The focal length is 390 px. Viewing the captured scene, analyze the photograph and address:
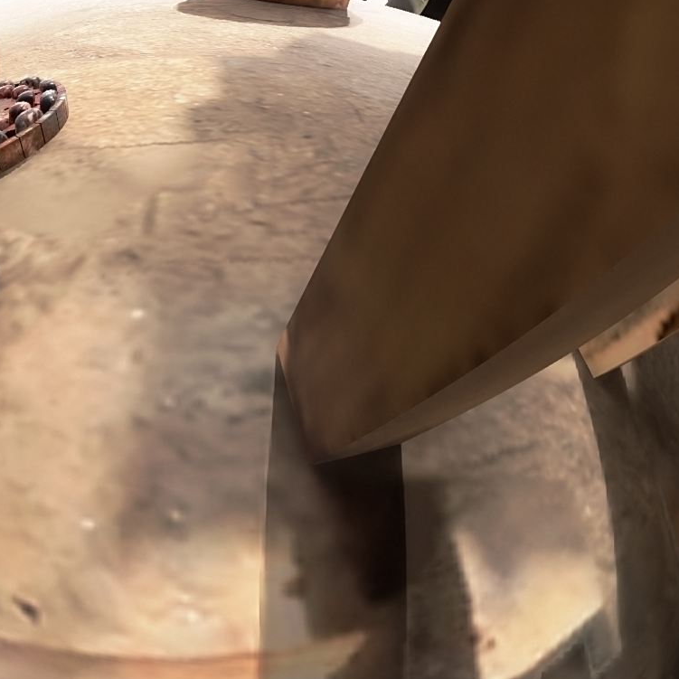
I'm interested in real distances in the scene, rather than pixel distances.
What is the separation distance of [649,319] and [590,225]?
15.6 cm

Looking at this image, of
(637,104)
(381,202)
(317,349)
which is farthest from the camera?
(317,349)

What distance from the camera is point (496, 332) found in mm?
46

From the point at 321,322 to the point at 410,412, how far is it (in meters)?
0.036

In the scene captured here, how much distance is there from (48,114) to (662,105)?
0.261m

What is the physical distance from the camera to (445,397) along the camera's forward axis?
2.52 inches

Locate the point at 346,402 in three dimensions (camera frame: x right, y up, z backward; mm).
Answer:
(2, -14, -86)

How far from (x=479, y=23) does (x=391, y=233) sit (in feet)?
0.121

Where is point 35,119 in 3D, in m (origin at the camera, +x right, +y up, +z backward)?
(-0.168, 0.125, -0.149)

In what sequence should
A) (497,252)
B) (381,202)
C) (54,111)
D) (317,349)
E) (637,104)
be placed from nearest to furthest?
(637,104) < (497,252) < (381,202) < (317,349) < (54,111)

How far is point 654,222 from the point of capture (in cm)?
2.6

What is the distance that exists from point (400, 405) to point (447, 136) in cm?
4.4

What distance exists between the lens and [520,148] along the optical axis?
3.8 centimetres

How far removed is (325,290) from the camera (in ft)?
0.299

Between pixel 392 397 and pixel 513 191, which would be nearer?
pixel 513 191

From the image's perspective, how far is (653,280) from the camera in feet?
0.133

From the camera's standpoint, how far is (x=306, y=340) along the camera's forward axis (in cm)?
10.5

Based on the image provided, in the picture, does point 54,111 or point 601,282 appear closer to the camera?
point 601,282

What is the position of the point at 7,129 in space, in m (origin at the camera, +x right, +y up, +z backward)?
(-0.185, 0.120, -0.141)

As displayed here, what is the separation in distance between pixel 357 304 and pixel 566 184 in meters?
0.049

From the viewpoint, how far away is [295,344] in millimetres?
115

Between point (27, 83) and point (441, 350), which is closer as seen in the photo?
point (441, 350)

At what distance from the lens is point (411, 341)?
62 mm
